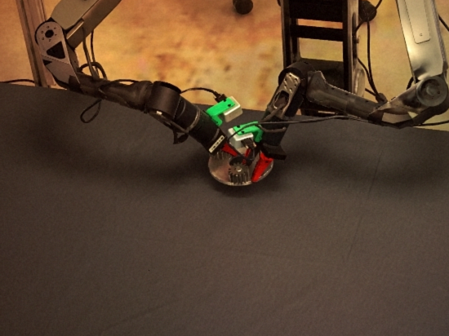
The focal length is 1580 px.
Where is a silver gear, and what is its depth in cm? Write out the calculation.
Location: (237, 174)
Edges: (237, 162), (240, 183)
Span in pixels = sqrt((240 - 237)^2 + (183 - 162)^2) = 21 px
Physical span ≈ 4.4 cm
Depth = focal length * physical span / span in pixels = 1580 * 4.4 / 21 = 331.0 cm
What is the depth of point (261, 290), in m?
3.110
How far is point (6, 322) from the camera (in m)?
3.106
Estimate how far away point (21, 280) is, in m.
3.189
